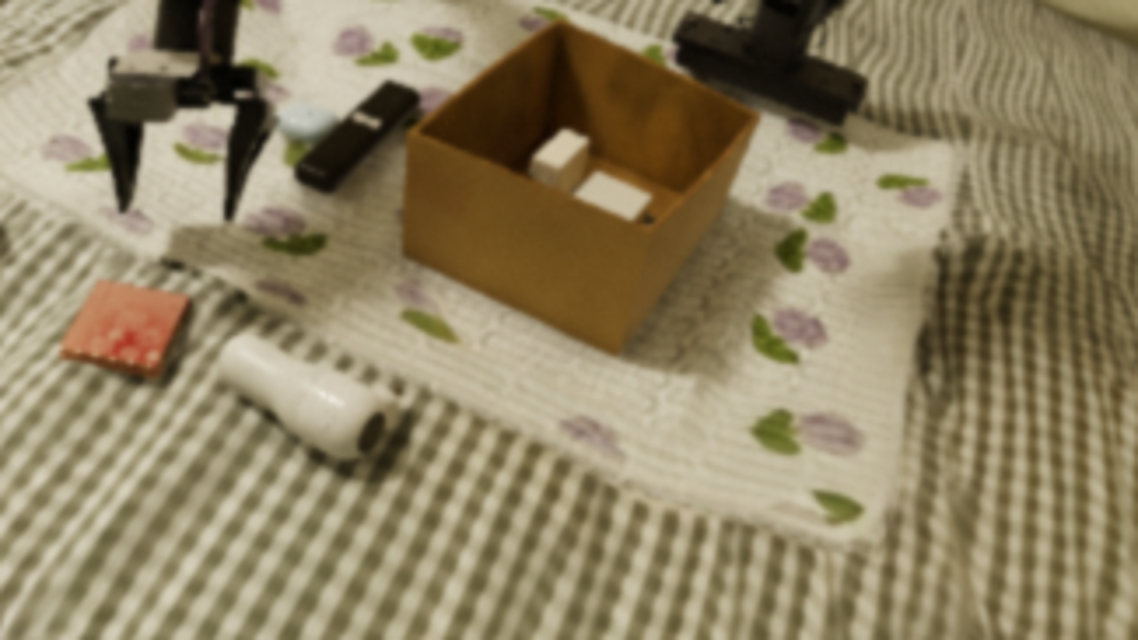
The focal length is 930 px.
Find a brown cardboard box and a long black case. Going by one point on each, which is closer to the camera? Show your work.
Brown cardboard box: pixel (614, 288), depth ≈ 60.6 cm
Long black case: pixel (355, 131), depth ≈ 76.2 cm
Depths: 60.6 < 76.2
Closer to the camera: brown cardboard box
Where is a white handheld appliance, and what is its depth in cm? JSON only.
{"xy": [260, 368], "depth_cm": 50.9}
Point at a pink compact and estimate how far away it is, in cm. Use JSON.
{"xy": [103, 330], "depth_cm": 53.4}
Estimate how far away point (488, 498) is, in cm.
51.4
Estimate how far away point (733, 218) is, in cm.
78.9
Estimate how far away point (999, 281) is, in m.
0.688
